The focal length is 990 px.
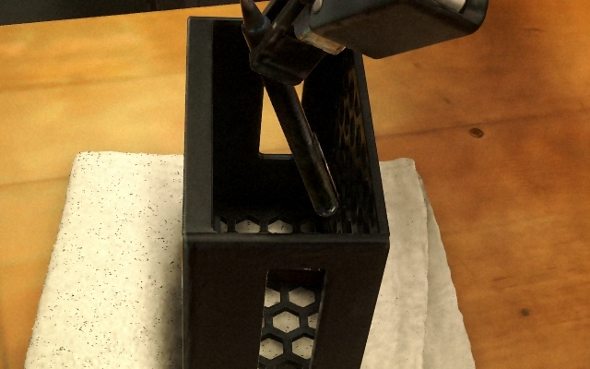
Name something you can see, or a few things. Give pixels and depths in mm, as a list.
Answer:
- pen [281,93]: 378 mm

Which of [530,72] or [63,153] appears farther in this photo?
[530,72]

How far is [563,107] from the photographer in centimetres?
64.4

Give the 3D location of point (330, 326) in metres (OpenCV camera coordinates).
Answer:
(0.015, 0.059, 0.410)

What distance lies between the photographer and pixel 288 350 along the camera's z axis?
485 millimetres

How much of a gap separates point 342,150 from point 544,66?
0.814ft

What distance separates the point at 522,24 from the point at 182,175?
288 millimetres

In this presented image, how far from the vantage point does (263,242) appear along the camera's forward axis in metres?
0.368

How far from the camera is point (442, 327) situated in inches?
20.09

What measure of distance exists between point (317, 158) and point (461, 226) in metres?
0.182

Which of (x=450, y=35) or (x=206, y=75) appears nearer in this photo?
(x=450, y=35)

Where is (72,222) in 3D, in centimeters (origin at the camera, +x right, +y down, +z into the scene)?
(-11.9, 2.0, 52.7)

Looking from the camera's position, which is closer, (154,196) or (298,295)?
(298,295)

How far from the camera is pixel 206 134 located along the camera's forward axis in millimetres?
402

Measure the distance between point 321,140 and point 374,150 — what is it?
0.113 metres

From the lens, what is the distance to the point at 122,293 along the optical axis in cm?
50.1

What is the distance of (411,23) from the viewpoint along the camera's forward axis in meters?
0.285

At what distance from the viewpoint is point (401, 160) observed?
22.26 inches
